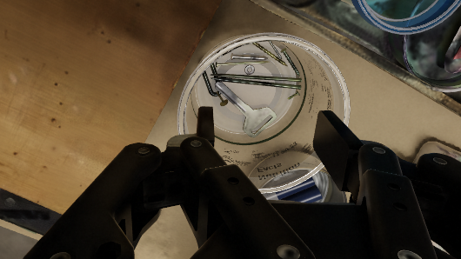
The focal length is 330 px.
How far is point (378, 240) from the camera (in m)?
0.074
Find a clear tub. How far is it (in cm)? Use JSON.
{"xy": [277, 167], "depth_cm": 25.4}
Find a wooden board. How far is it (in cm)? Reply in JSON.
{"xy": [108, 36], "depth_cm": 24.1}
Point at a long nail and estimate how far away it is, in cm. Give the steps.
Location: (273, 83)
Opposite edges: (210, 78), (301, 87)
Span in the image = √((301 - 210)² + (87 - 78)²) = 91 px
Actual span ≈ 7.9 cm
Depth = focal length × actual span / span in the image = 330 × 7.9 / 91 = 28.6 cm
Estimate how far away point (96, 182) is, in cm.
9.6
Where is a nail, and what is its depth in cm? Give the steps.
Location: (221, 75)
Opposite edges: (210, 74), (301, 80)
Span in the image = √((301 - 210)² + (80 - 74)²) = 91 px
Actual span ≈ 7.8 cm
Depth = focal length × actual span / span in the image = 330 × 7.8 / 91 = 28.3 cm
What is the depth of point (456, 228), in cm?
11.4
